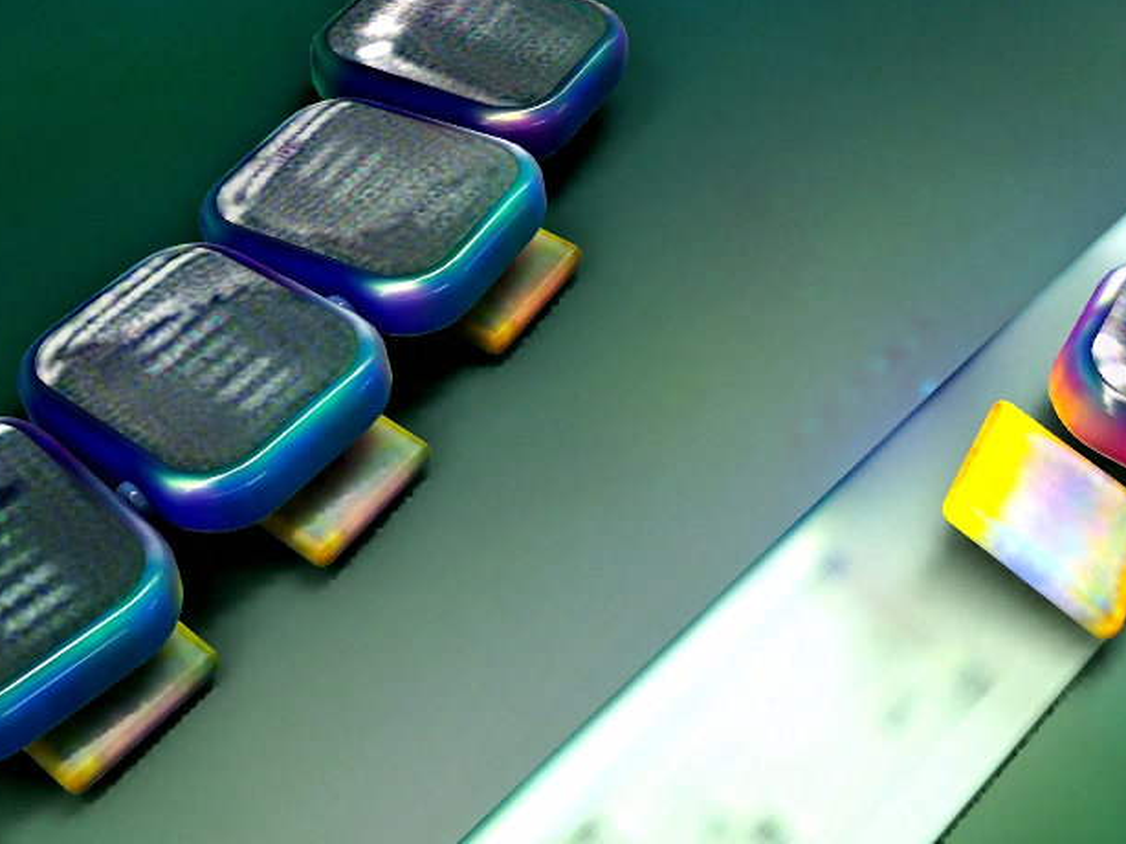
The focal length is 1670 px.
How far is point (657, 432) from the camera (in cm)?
26.4
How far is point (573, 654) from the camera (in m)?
0.239
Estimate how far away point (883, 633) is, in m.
0.241
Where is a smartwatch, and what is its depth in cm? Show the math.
Position in the image: (182, 349)
Edges: (99, 475), (308, 289)
Size in pixels = √((308 − 99)² + (475 − 289)²) = 280 px
Actual size ≈ 4.1 cm
Distance from the camera = focal length × actual size ÷ size in pixels = 1670 × 4.1 ÷ 280 = 24.5 cm
